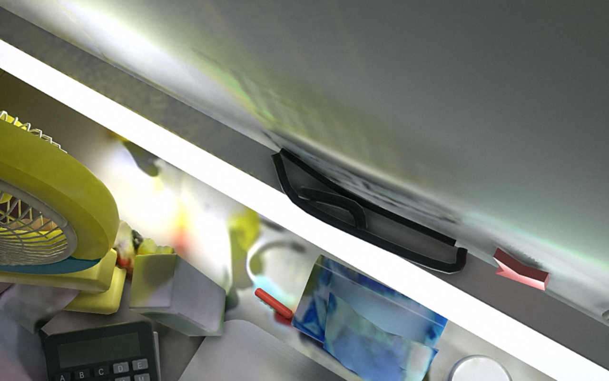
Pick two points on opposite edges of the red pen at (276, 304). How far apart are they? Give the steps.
Physical size ≈ 4.9 cm
Opposite edges: (255, 290), (291, 315)
Size in pixels = √((291 - 255)² + (315 - 290)²) = 44 px
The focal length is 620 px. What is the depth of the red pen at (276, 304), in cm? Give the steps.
Depth = focal length · physical size / size in pixels = 620 · 4.9 / 44 = 69.0 cm
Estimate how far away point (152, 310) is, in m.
0.564
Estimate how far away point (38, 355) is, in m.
0.680
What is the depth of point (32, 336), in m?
0.680
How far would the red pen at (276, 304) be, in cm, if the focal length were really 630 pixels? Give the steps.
Depth = focal length · physical size / size in pixels = 630 · 4.9 / 44 = 70.2 cm
